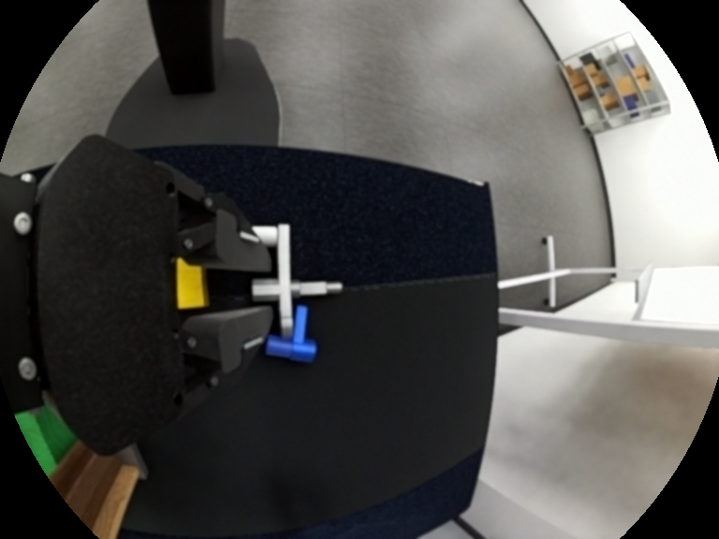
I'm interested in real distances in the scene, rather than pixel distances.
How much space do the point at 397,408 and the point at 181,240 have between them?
0.255m

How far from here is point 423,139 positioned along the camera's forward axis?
1.177 metres

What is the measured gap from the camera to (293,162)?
21.3 cm

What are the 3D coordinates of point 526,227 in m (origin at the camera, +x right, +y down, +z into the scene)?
(1.174, -0.293, 1.539)

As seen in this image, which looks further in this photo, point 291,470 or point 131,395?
point 291,470

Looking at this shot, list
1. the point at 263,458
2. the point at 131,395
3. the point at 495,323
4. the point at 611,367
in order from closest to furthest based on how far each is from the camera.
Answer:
the point at 131,395 < the point at 263,458 < the point at 495,323 < the point at 611,367

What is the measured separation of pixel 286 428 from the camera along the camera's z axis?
202 millimetres

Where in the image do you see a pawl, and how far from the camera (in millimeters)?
(281, 347), 188 millimeters

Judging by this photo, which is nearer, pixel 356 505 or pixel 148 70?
pixel 356 505

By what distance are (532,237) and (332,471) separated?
1913 millimetres

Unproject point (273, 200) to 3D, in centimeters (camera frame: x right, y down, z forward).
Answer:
(-7.3, -5.8, 20.6)

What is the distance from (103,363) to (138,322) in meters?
0.016

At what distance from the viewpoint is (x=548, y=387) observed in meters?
0.625

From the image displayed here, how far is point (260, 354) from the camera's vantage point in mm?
197

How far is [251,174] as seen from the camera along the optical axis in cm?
19.8

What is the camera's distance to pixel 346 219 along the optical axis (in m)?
0.232

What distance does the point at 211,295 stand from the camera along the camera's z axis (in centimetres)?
18.4

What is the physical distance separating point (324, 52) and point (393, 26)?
671mm

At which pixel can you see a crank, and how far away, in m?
[273, 293], 0.186 m
